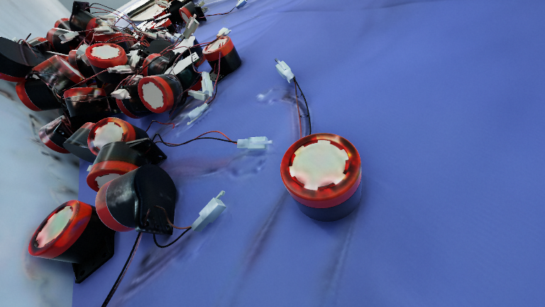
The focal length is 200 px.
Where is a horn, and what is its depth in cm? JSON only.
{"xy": [333, 167], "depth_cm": 12.6}
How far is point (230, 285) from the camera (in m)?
0.142
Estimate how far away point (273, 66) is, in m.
0.304
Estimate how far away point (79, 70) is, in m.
0.383
